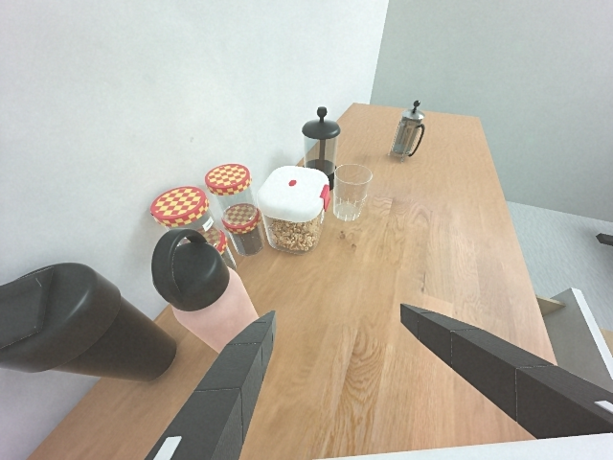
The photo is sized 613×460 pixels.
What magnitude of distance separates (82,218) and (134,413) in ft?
0.93

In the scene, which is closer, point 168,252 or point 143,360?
point 168,252

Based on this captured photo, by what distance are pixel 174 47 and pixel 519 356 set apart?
0.45 metres

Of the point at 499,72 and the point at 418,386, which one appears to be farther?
the point at 499,72

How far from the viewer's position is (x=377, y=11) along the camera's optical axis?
1.13m

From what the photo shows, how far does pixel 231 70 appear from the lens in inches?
15.11

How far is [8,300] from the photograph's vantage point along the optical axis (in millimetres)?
184

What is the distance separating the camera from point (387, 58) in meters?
1.46

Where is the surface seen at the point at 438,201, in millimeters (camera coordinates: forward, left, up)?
(614, -385, 83)

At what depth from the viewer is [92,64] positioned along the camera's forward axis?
22.2cm

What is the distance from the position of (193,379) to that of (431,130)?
1184mm

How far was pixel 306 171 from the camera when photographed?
0.47 meters

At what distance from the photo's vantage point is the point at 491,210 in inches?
23.08

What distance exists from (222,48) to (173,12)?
0.09 metres

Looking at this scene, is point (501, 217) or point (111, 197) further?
point (501, 217)

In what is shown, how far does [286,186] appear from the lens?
0.43 m

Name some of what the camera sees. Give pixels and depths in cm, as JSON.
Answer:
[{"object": "clear cereal container", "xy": [285, 206], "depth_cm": 38.7}, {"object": "clear jar", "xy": [232, 213], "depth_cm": 38.4}, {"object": "black drink container", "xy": [136, 353], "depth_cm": 26.7}]

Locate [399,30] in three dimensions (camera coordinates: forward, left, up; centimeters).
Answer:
(134.4, -59.8, 128.0)
